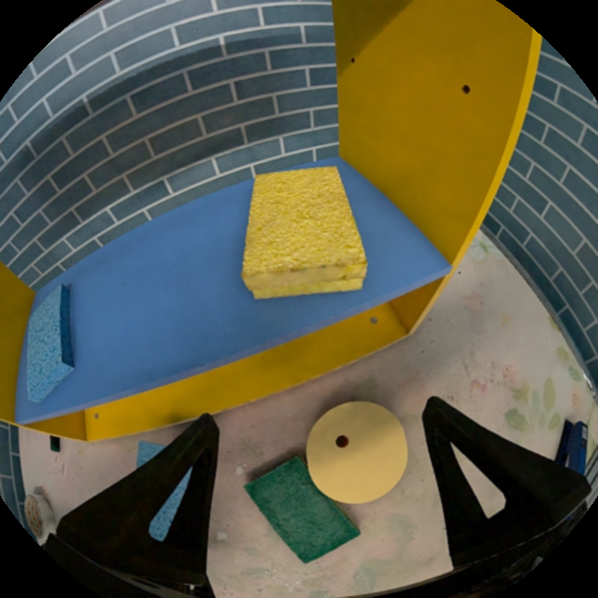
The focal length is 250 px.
Which sits closer to the camera, the blue cleaning sponge at pixel x=49, y=368 or the dark green cleaning sponge at pixel x=298, y=524, in this frame? Answer in a sentence.
The blue cleaning sponge sits closer.
Less than 30 centimetres from the camera: is that where the point at x=271, y=476 is? Reply YES or NO.
YES
distance camera the pale yellow disc at pixel x=365, y=448
(in cm) Tell me briefly.
Roughly 20.1 centimetres from the viewpoint.
In terms of distance to the camera, which is greater: the point at x=407, y=428 or the yellow cleaning sponge at pixel x=307, y=203? Tell me briefly.
Probably the point at x=407, y=428.
Compute the depth of the point at x=254, y=537 in camera coordinates. (in cm) Answer in a sentence.
It's about 18.0 centimetres away.
The point at x=238, y=569 and the point at x=62, y=204: how much farther off is the second one? (in cm) Tell me briefly.
Around 11.7 centimetres deeper.
